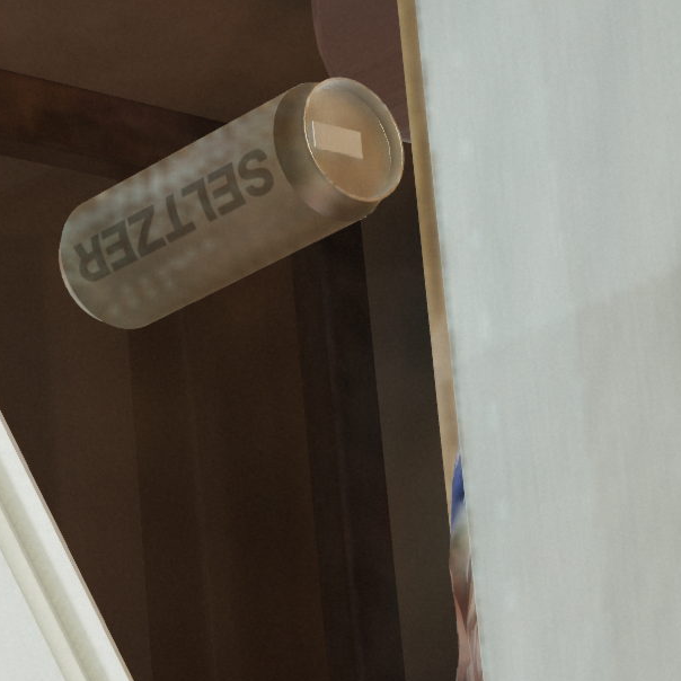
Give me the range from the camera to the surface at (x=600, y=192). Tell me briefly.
The surface at (x=600, y=192) sits about 0.545 meters away.
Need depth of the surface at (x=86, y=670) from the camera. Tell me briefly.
It's about 0.533 meters away.
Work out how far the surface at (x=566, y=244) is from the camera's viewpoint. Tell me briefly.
Close to 0.550 meters.
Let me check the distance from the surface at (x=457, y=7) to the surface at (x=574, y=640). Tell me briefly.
0.118 meters
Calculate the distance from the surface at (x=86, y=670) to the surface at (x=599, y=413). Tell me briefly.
Roughly 0.093 meters in a straight line.
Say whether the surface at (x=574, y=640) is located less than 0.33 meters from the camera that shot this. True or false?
false
